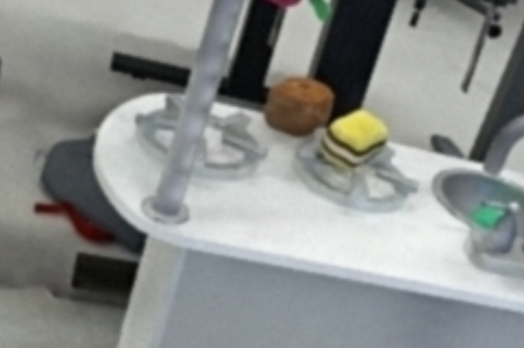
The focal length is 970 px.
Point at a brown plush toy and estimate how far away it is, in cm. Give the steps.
Pixel: (312, 109)
Endpoints: (267, 98), (330, 115)
Apparent span = √((330 − 267)² + (115 − 98)²) = 65 px
True span ≈ 7.4 cm
Depth = focal length × true span / apparent span = 970 × 7.4 / 65 = 110.4 cm
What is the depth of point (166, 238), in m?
0.856
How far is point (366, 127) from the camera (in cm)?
103.0
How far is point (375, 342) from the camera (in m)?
0.942
